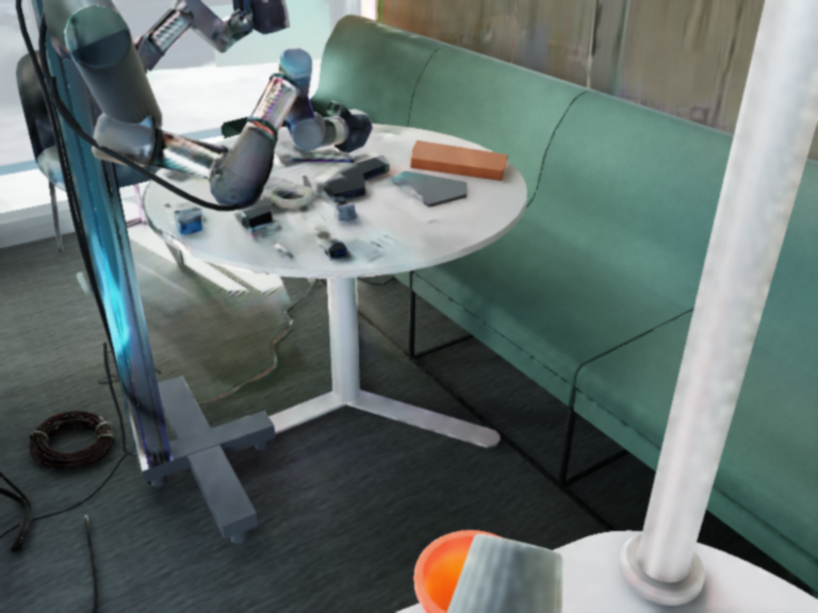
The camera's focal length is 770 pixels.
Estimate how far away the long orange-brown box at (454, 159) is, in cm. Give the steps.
Real span ≈ 27.3 cm
Opposite edges: (411, 153), (505, 167)
Apparent span = sqrt((505 - 411)^2 + (167 - 153)^2) = 95 px
Distance from the camera = focal length * real span / apparent span = 770 * 27.3 / 95 = 221.3 cm
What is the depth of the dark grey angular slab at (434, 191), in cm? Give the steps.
Real span ≈ 19.6 cm
Opposite edges: (395, 184), (466, 197)
Apparent span = sqrt((466 - 395)^2 + (197 - 184)^2) = 72 px
Distance from the camera = focal length * real span / apparent span = 770 * 19.6 / 72 = 209.6 cm
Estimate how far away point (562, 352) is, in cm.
194.7
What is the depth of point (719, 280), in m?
0.29
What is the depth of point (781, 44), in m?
0.25
